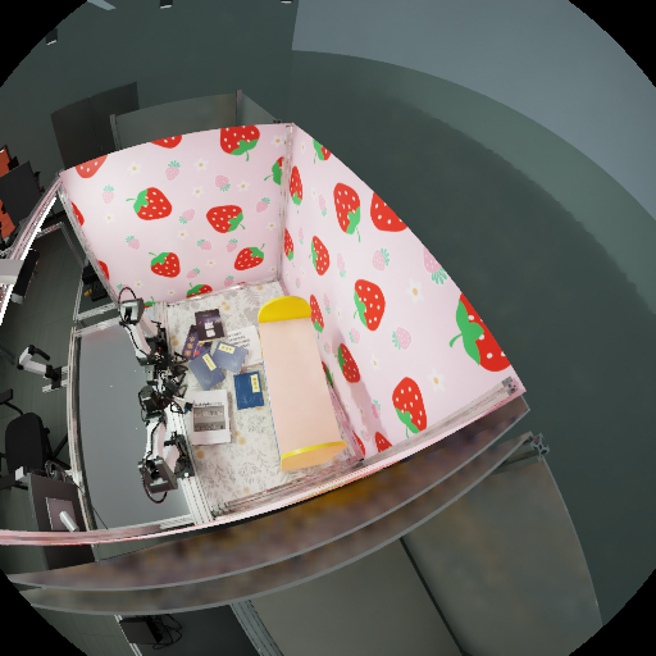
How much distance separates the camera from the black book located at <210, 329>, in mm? 1383
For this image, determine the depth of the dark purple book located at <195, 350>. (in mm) 1324
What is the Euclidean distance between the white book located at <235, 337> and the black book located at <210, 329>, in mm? 146
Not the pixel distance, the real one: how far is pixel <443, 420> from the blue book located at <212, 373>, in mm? 1070
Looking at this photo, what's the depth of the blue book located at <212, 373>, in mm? 1259
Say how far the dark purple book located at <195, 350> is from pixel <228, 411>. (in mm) 374
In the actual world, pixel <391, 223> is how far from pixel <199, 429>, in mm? 1103
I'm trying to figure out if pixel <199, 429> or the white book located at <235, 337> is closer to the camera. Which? pixel <199, 429>
